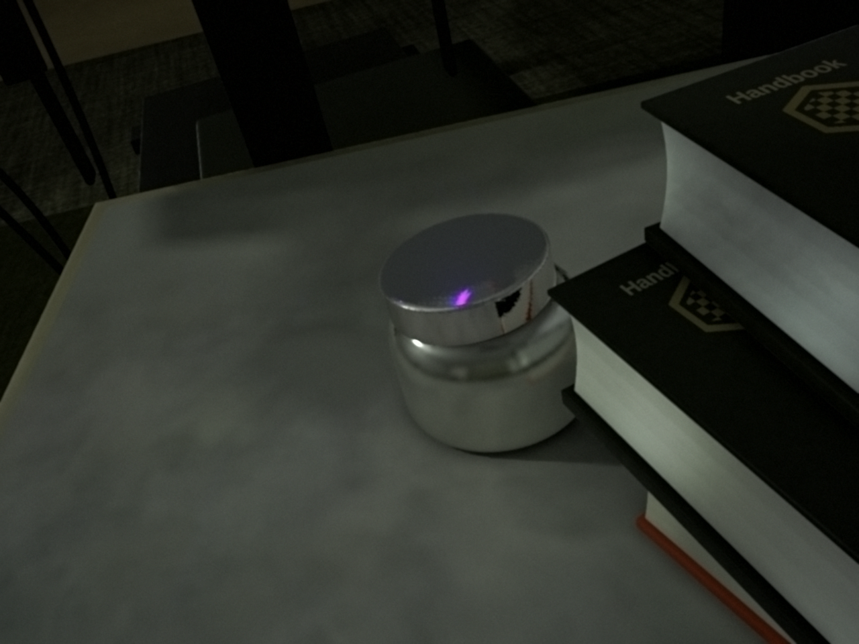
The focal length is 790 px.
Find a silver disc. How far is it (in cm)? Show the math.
Pixel: (457, 305)
Edges: (386, 306), (551, 251)
Apparent span = sqrt((551 - 386)^2 + (306 - 251)^2) = 174 px
Physical span ≈ 6.0 cm
Distance = focal length * physical span / apparent span = 790 * 6.0 / 174 = 27.2 cm
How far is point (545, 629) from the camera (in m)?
0.24
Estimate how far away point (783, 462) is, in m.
0.16
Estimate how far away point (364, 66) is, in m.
1.27
